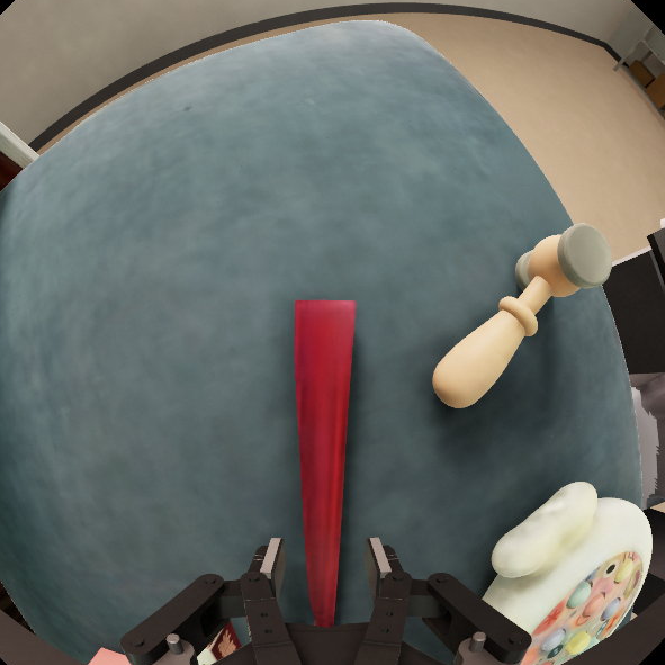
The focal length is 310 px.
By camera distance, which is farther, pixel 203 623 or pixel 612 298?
pixel 612 298

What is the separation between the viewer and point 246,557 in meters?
0.162

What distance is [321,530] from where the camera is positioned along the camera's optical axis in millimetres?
147

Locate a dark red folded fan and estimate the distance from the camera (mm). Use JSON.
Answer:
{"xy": [323, 451], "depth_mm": 154}

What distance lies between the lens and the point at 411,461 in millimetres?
174

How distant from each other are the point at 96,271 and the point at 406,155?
24.5 centimetres

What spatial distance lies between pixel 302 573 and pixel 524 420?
17.9 centimetres

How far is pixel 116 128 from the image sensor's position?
0.662ft

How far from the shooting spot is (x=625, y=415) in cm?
18.1

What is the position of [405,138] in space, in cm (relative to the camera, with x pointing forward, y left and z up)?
(20.4, -5.7, 14.7)

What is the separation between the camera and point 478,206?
0.198 metres

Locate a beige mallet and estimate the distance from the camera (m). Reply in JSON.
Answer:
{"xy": [450, 382], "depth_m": 0.154}

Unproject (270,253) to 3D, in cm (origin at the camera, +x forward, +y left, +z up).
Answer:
(18.8, 3.8, 4.9)

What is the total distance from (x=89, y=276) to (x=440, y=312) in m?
0.249

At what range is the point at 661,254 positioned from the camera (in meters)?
0.197

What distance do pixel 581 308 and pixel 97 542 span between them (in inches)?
16.49

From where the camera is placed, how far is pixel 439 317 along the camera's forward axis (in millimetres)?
186

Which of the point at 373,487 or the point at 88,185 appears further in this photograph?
the point at 88,185
